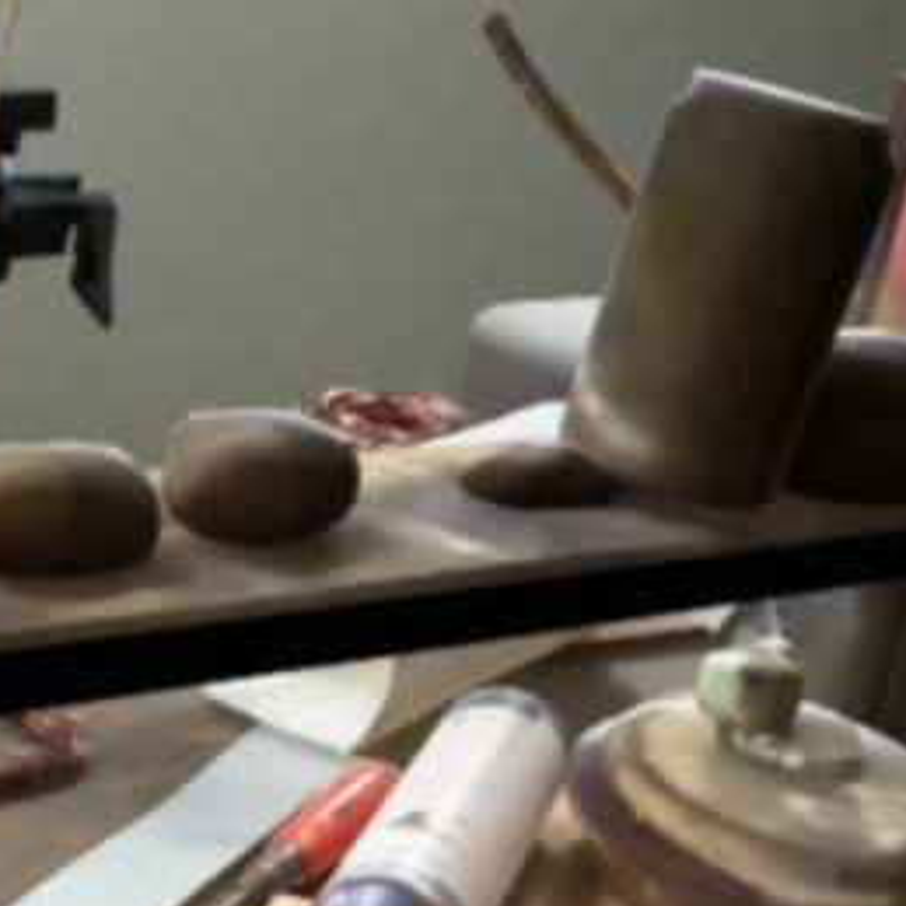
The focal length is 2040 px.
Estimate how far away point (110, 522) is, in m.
0.61
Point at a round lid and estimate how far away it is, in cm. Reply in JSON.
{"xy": [799, 862], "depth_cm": 86.3}
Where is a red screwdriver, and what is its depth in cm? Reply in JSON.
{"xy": [309, 855], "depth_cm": 90.4}
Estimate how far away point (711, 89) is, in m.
0.68
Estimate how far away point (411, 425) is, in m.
1.28
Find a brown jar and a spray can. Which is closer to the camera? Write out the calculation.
Brown jar: pixel (662, 418), depth: about 70.2 cm
Spray can: pixel (435, 820), depth: about 84.4 cm
Comparison: 70.2 < 84.4
Closer: brown jar
